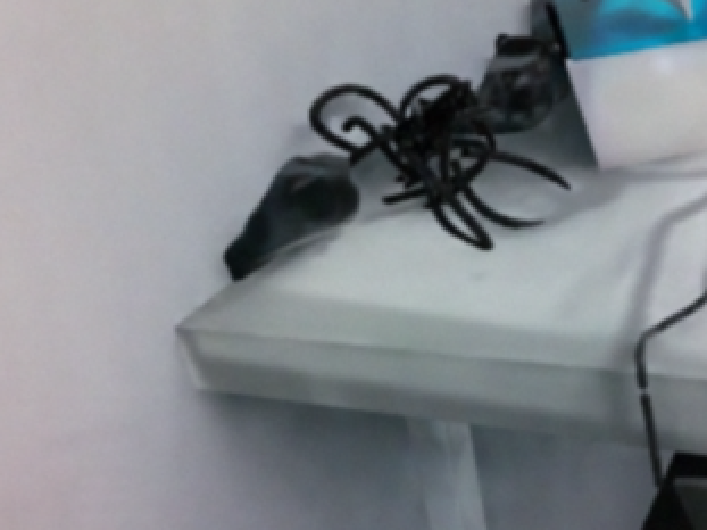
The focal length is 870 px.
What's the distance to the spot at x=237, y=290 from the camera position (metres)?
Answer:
0.406 meters
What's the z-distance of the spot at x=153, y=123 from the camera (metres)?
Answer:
0.370 meters
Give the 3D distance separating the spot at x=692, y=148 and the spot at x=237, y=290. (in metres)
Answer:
0.240 meters
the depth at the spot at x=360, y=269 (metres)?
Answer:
0.399 meters
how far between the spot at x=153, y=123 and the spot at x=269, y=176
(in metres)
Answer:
0.077 meters
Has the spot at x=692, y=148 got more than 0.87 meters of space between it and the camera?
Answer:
no
